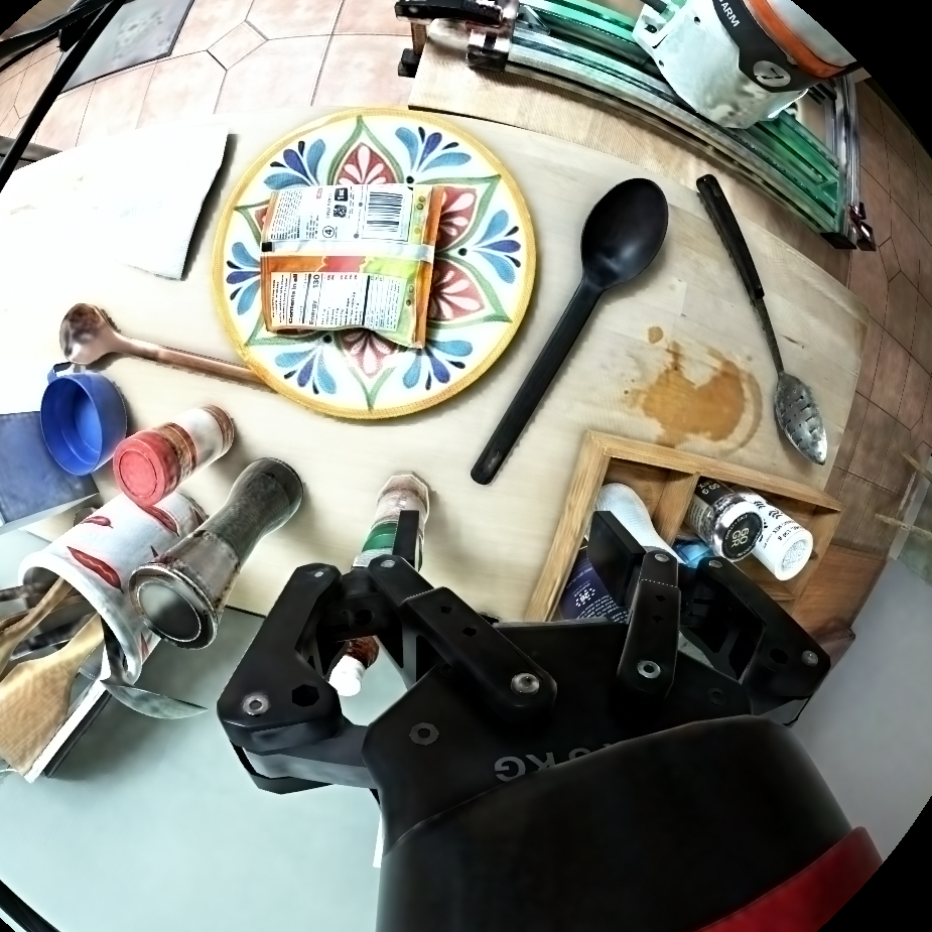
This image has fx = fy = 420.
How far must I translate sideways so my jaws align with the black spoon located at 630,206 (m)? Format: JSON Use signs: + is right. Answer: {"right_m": 0.133}
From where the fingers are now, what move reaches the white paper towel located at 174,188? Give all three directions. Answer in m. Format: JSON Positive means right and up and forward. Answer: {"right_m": -0.258, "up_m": 0.228, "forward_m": 0.179}
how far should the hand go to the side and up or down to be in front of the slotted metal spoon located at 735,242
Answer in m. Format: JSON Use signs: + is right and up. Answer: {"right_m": 0.245, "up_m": 0.187}
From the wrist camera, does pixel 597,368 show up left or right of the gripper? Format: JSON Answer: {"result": "right"}
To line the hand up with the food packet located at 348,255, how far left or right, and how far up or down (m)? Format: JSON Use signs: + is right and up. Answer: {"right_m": -0.092, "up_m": 0.136}
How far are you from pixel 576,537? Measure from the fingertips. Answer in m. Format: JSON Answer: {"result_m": 0.194}
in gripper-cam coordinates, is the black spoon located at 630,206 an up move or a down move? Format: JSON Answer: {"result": "up"}
